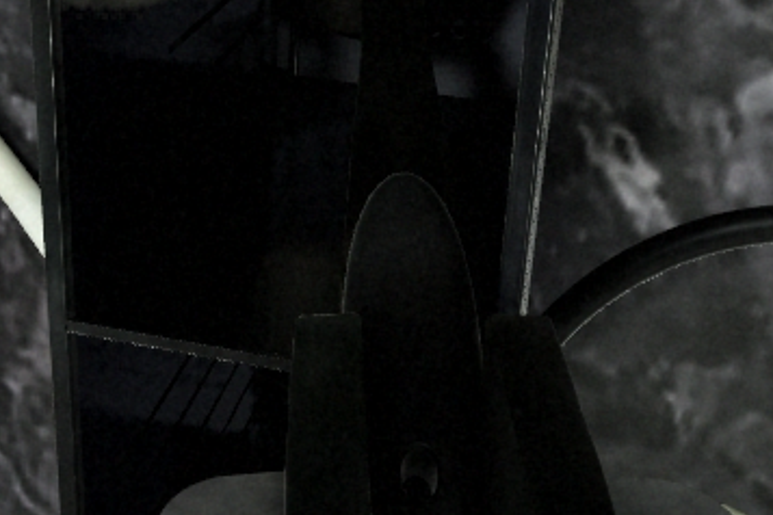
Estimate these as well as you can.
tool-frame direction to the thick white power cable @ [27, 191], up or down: down
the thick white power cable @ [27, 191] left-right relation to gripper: left
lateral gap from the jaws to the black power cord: right by 51 mm
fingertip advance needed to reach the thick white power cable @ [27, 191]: 140 mm
